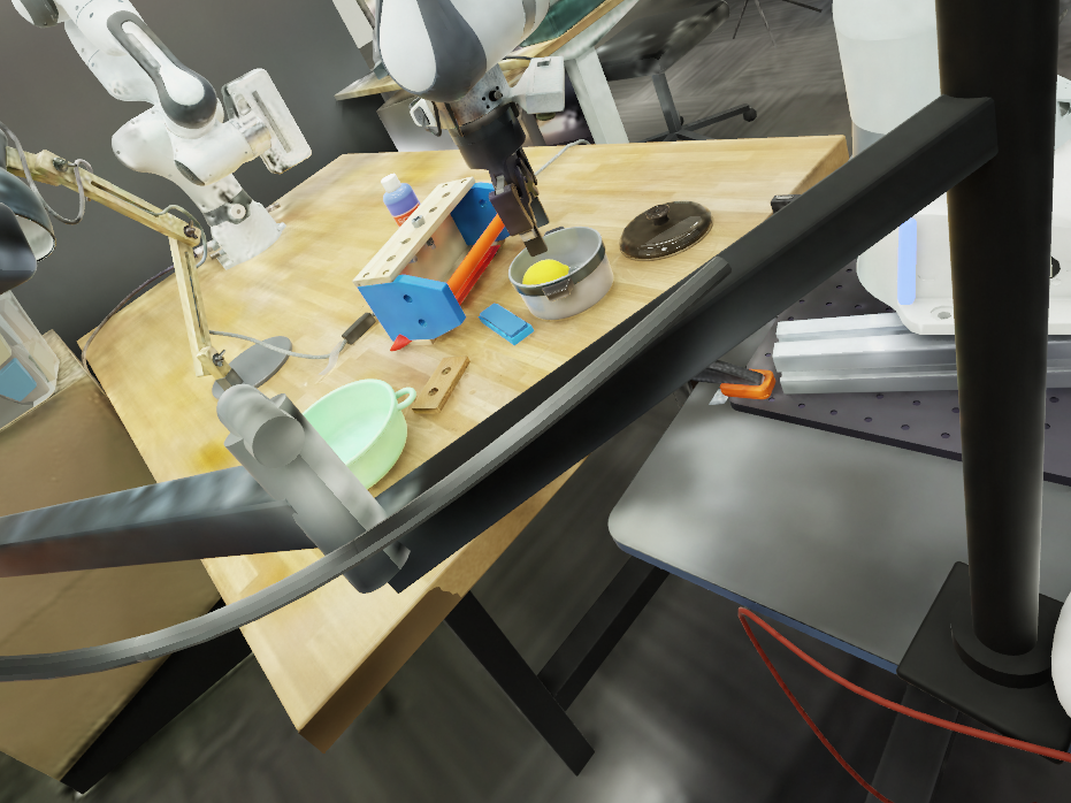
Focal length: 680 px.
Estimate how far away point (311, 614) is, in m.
0.631
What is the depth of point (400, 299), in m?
0.887
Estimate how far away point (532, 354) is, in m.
0.803
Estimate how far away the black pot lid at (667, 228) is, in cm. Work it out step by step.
True span ≈ 12.2 cm
Opposite edges: (621, 252), (708, 209)
Apparent span = √((708 − 621)² + (252 − 209)²) = 97 px
Distance = focal length × true span ÷ apparent span = 680 × 12.2 ÷ 97 = 85.5 cm
